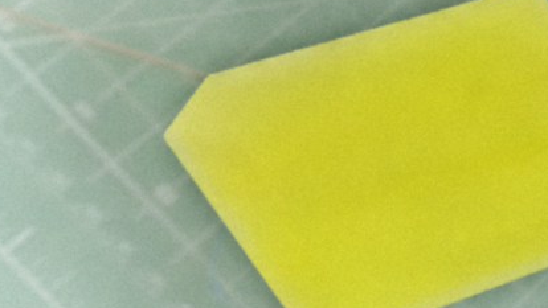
Tell me the distance from the camera to point (252, 113). I need it in millimeters. Format: JSON
Answer:
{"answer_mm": 136}
Can you tell how far the yellow card located at (508, 146) is from the camera (millimeters)? Format: JSON
Answer:
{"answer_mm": 130}
What distance separates point (494, 299) from the camera (millimeters)? Format: JSON
Answer:
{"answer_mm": 132}
Could you check if point (453, 258) is closer to the camera than 300mm? Format: JSON
Answer:
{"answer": true}
Let me know the depth of point (441, 209). I need it in millimeters. Format: JSON
Answer:
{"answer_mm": 131}
Work out how far point (457, 81) is from the camera's viewpoint. I need it in millimeters. Format: JSON
Answer:
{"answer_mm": 131}
